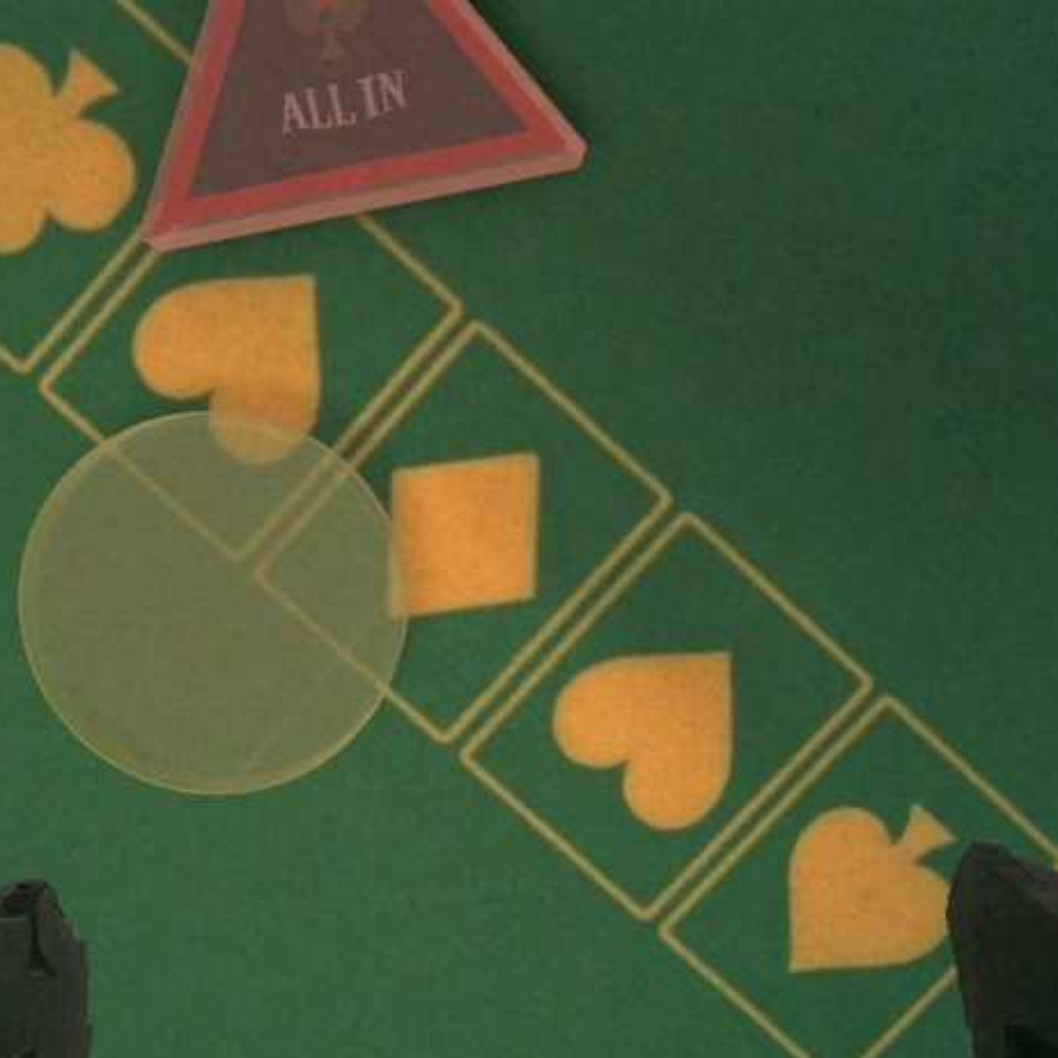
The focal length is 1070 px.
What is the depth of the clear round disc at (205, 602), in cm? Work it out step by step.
Actual span: about 6.0 cm
Edges: (18, 602), (408, 602)
Span in the image = 408 - 18 = 390 px
Distance = focal length * actual span / span in the image = 1070 * 6.0 / 390 = 16.5 cm
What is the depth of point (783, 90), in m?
0.166
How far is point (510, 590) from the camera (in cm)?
17.4
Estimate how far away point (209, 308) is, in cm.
17.0
